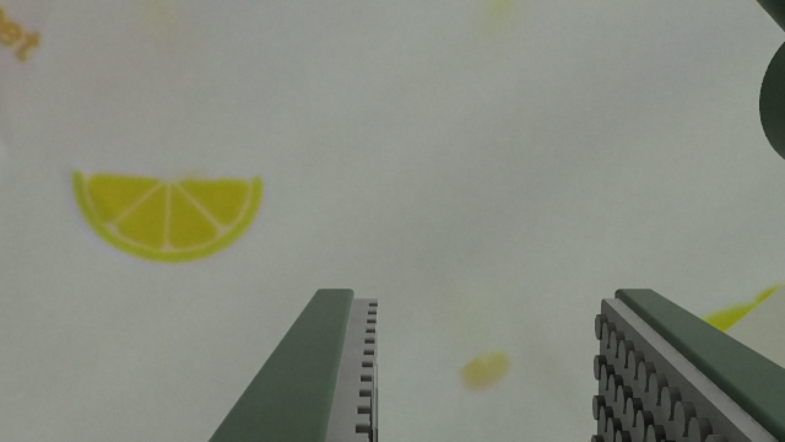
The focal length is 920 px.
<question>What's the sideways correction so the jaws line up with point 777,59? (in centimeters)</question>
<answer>Approximately 14.3 cm right.</answer>
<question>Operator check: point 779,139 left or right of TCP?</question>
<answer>Right, judging by the image.</answer>
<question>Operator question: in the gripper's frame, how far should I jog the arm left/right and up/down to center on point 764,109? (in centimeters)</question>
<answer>Move the gripper 14.0 cm right and 3.0 cm up.</answer>
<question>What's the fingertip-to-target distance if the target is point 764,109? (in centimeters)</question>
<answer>30.4 cm from the fingertips.</answer>
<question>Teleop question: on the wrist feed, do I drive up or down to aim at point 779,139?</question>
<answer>Up, as the camera sees it.</answer>
